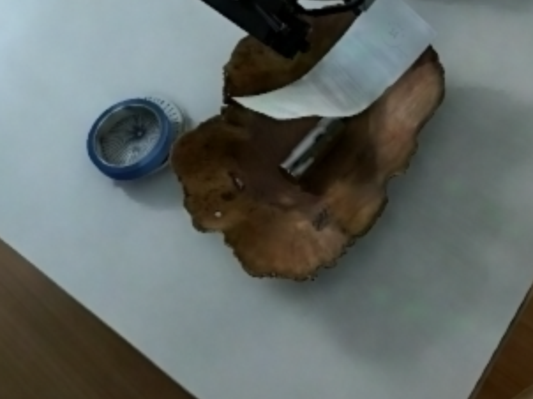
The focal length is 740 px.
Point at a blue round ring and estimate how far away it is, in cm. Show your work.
Pixel: (152, 110)
Edge pixels: (99, 170), (162, 107)
Span in the image = √((162 − 99)² + (170 − 107)²) = 89 px
Physical span ≈ 9.7 cm
Depth = focal length × physical span / span in the image = 740 × 9.7 / 89 = 80.7 cm
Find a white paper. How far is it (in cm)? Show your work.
Pixel: (343, 78)
Edge pixels: (279, 118), (418, 16)
Span in the image = √((418 − 279)² + (118 − 16)²) = 172 px
Physical span ≈ 17.5 cm
Depth = focal length × physical span / span in the image = 740 × 17.5 / 172 = 75.3 cm
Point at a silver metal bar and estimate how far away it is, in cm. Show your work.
Pixel: (309, 154)
Edge pixels: (285, 178), (339, 118)
Span in the image = √((339 − 285)² + (178 − 118)²) = 81 px
Physical span ≈ 8.3 cm
Depth = focal length × physical span / span in the image = 740 × 8.3 / 81 = 75.8 cm
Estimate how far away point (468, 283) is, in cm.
67.2
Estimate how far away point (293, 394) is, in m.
0.652
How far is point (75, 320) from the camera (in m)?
1.538
